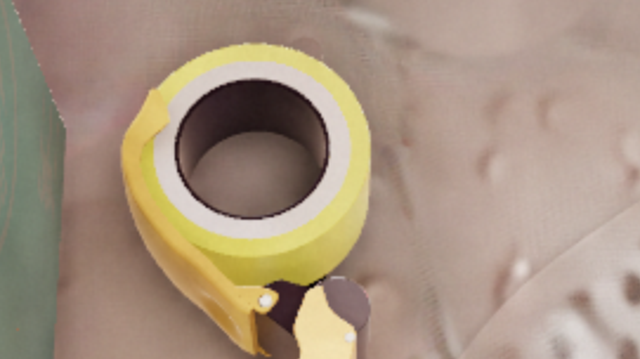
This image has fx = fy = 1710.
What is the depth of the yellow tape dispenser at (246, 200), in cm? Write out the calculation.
Actual size ≈ 14.2 cm
Endpoints: (246, 45), (246, 351)
Apparent size = 351 - 45 = 306 px
Distance from the camera = focal length × actual size / apparent size = 1710 × 14.2 / 306 = 79.4 cm
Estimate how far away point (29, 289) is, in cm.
73.5
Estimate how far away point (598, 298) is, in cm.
79.0
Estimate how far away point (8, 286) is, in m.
0.693
